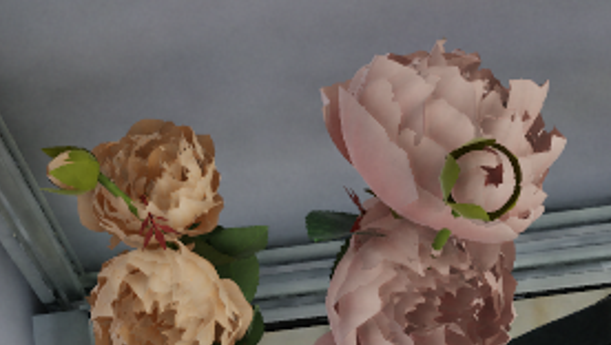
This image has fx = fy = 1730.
Checking: how far is the pink peony spray located at (459, 144) from my camera right now? Use m. Answer in JSON.
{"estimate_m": 0.52}
Verify: the peach flower located at (187, 293) has smaller depth from the camera than the spot at pixel (596, 259). Answer in JSON.
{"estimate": true}
depth from camera for the spot at pixel (5, 235)
Use m. Answer in JSON.
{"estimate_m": 1.07}
What's the depth to the spot at pixel (282, 231)? Use m. Answer in JSON.
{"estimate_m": 1.26}
How far does the camera sit from the spot at pixel (284, 226)? Use m. Answer in JSON.
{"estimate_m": 1.25}
